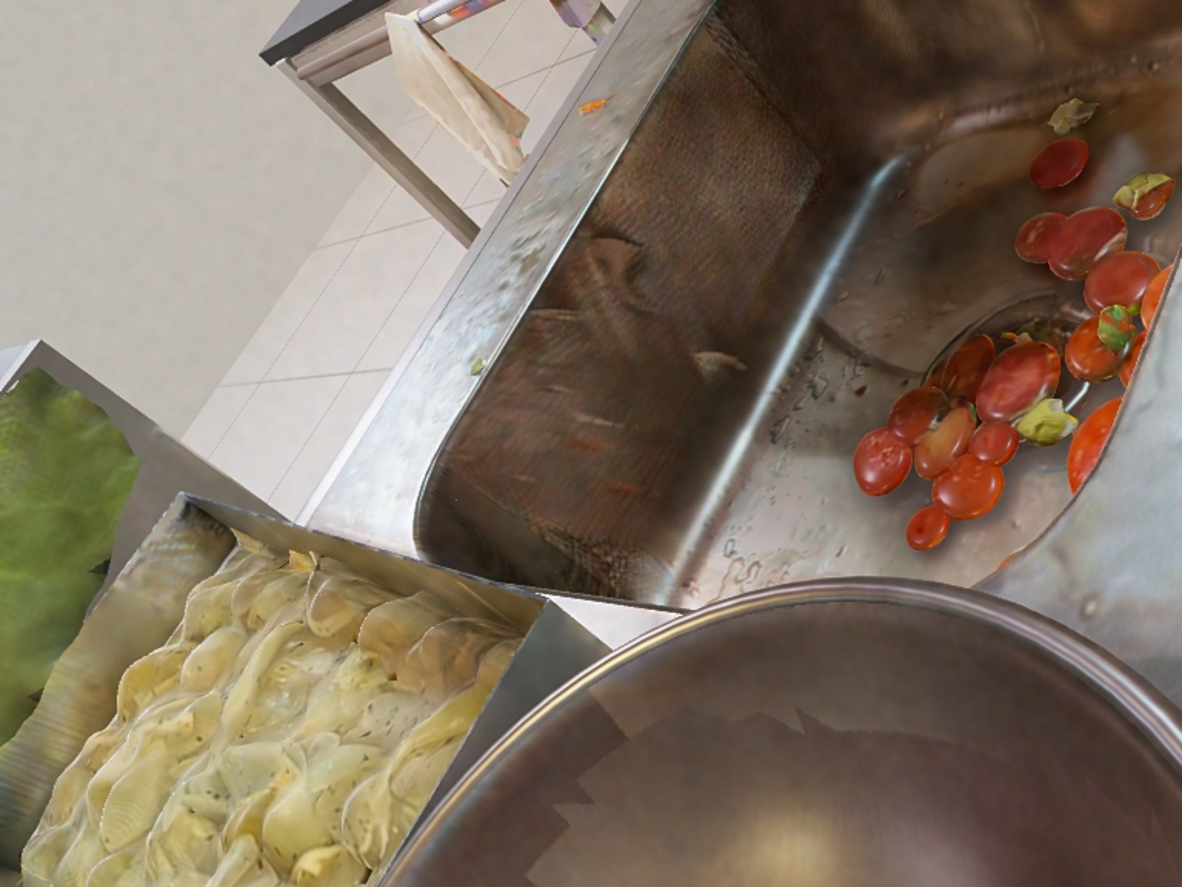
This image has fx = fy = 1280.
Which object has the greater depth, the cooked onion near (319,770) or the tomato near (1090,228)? The tomato
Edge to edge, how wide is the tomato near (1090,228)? Roughly 0.061 meters
